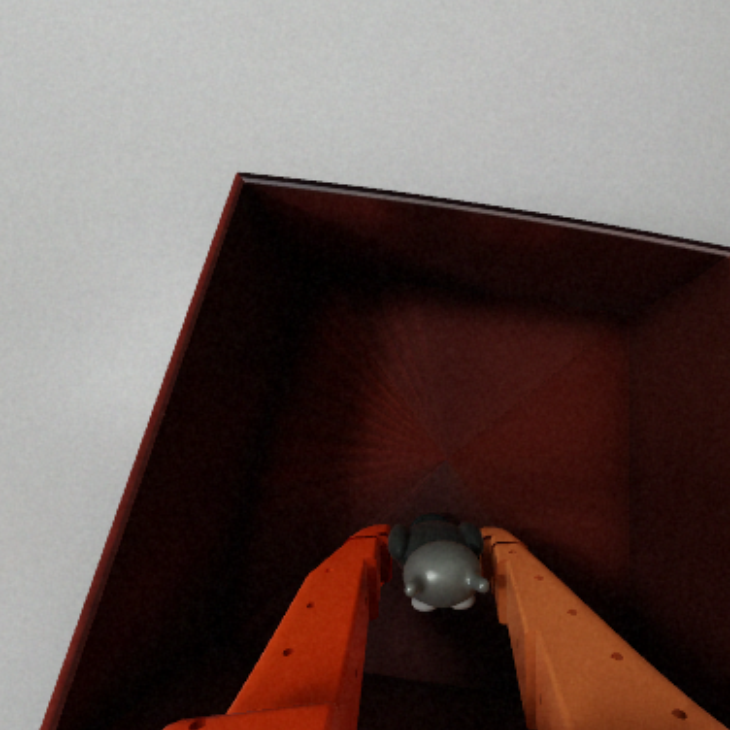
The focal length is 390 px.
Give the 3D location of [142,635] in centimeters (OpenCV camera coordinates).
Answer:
(-4.0, 5.2, 9.4)

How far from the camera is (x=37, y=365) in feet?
0.508

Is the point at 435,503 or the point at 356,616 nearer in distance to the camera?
the point at 356,616

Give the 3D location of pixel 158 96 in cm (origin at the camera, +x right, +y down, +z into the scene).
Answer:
(-8.0, -11.4, 17.5)

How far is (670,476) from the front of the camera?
0.087m

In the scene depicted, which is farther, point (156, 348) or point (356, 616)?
point (156, 348)

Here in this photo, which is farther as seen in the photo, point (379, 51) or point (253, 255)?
point (379, 51)

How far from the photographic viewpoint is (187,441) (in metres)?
0.095

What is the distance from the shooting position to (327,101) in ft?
0.531

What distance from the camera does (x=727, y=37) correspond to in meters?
0.136

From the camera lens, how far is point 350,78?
0.534ft

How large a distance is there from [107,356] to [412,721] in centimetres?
13.8

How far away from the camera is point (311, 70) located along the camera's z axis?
0.547ft

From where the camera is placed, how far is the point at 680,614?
0.260 feet

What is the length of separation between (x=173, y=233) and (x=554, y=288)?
13.8 cm

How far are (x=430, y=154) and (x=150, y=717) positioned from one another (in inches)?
6.96

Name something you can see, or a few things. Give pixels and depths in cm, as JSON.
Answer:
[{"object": "grey figurine", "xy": [445, 550], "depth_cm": 7.8}]
